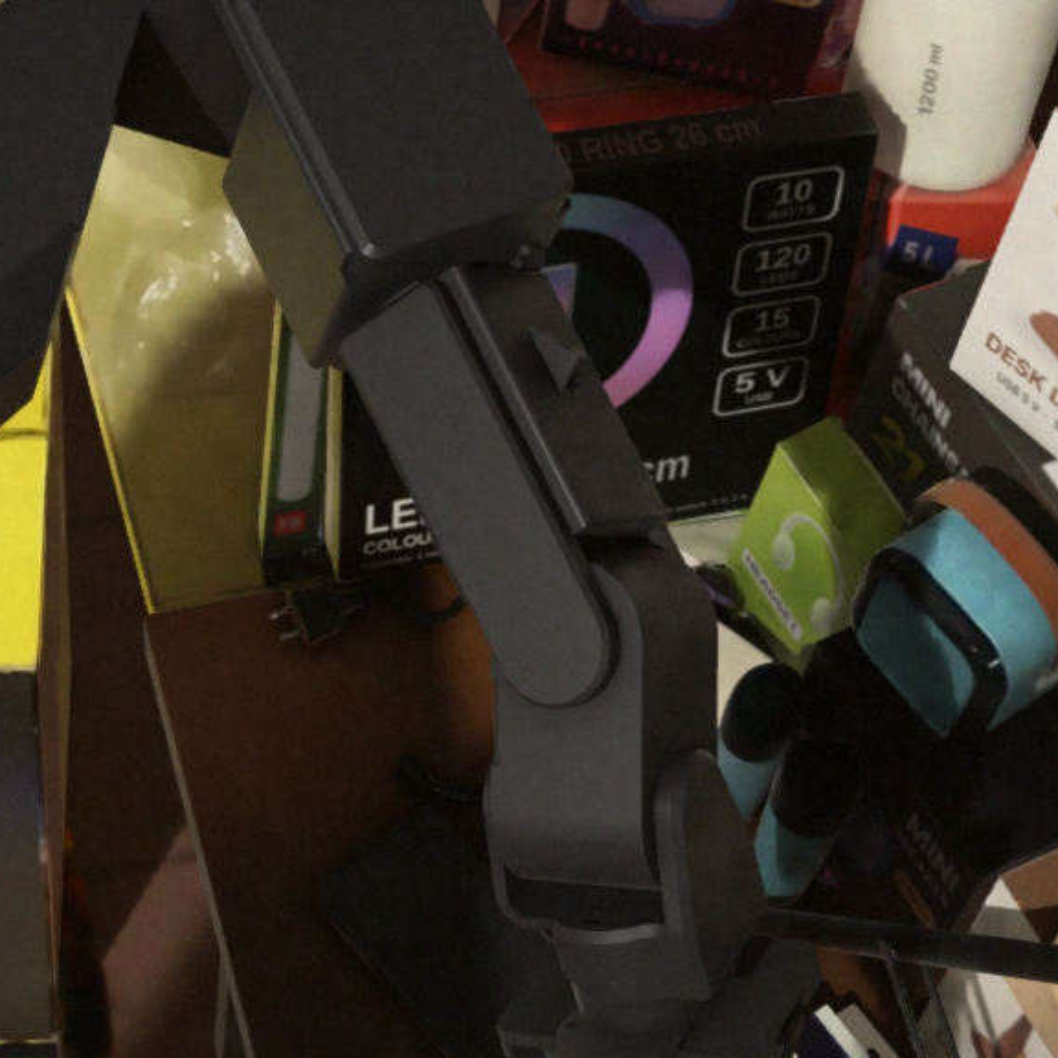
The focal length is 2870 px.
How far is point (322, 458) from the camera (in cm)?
148.3
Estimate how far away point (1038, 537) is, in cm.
132.5
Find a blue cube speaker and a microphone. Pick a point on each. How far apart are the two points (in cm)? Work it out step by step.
Blue cube speaker: at (956, 660), depth: about 126.1 cm
Microphone: at (832, 794), depth: about 131.6 cm
Gap in the image plane: about 8.2 cm
Depth gap = 131.6 - 126.1 = 5.5 cm
Straight-line distance = sqrt(gap in the image plane^2 + depth gap^2) = sqrt(8.2^2 + 5.5^2) = 9.9 cm
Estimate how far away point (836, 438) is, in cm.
139.8
